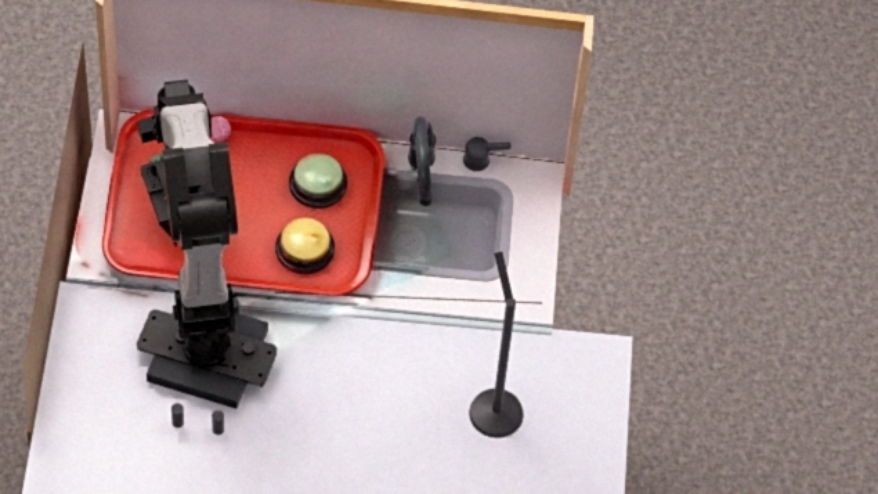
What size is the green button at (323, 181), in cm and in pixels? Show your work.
Actual size ≈ 8.8 cm
Opposite edges: (288, 181), (346, 181)
Apparent size = 346 - 288 = 58 px
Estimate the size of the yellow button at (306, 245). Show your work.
Actual size ≈ 9.0 cm
Opposite edges: (275, 245), (334, 245)
Apparent size = 334 - 275 = 59 px
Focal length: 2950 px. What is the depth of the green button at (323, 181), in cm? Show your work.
Distance from the camera = focal length × actual size / apparent size = 2950 × 8.8 / 58 = 447.6 cm
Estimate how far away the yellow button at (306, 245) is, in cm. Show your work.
Distance from the camera = focal length × actual size / apparent size = 2950 × 9.0 / 59 = 450.0 cm
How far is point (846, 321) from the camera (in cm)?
525.9
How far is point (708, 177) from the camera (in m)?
5.43
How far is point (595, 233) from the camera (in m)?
5.35
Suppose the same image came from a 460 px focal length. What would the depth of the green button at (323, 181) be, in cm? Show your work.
Distance from the camera = focal length × actual size / apparent size = 460 × 8.8 / 58 = 69.8 cm
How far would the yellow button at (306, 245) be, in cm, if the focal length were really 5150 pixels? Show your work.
Distance from the camera = focal length × actual size / apparent size = 5150 × 9.0 / 59 = 785.6 cm
